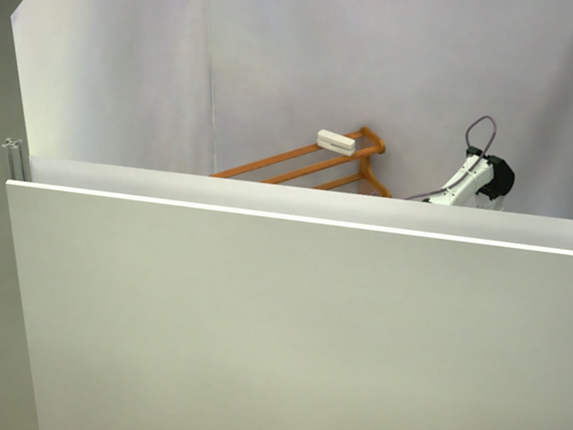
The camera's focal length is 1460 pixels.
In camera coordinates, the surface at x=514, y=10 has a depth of 3.55m.
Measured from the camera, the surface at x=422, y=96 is 3.75m away.
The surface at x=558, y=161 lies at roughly 3.78m from the camera.
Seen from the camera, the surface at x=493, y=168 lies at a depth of 3.39m.
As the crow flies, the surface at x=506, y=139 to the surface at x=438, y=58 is 0.29m.
